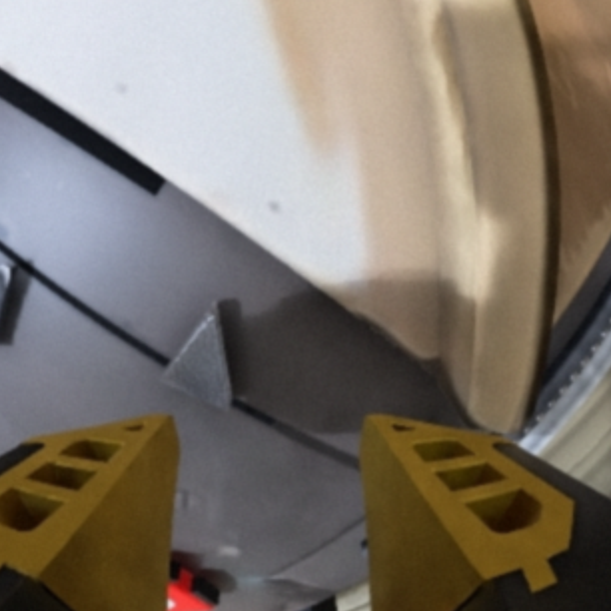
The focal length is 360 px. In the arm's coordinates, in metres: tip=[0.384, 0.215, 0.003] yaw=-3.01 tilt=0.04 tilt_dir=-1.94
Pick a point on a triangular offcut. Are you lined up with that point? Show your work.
Triangular offcut: pixel (198, 372)
Going straight down, the gripper lands at: (268, 364)
Error right in the image: about -0.022 m
Error up in the image: about 0.003 m
Image right, in the arm's axes = (cos(yaw), sin(yaw)) = (cos(-3.01), sin(-3.01)) = (-0.991, -0.131)
Image up, in the arm's axes = (-sin(yaw), cos(yaw)) = (0.131, -0.991)
Move = error right * image right + error up * image up = -0.022 * (-0.991, -0.131) + 0.003 * (0.131, -0.991) = (0.022, 0.000) m
Target = tip + move = (0.384, 0.215) + (0.022, 0.000) = (0.406, 0.215) m
Length of the move = sqrt(0.022^2 + 0.000^2) = 0.022 m
Lined up (within 0.02 m)? 0.022 >= 0.02, so no
